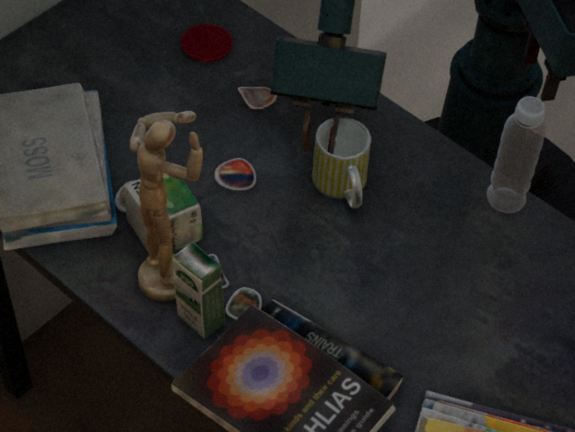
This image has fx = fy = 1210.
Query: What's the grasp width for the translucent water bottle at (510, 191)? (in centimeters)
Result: 6 cm
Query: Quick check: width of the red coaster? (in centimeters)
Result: 8 cm
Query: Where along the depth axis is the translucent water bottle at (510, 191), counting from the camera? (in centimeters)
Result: 174 cm
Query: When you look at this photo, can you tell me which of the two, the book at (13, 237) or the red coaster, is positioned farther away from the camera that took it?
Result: the red coaster
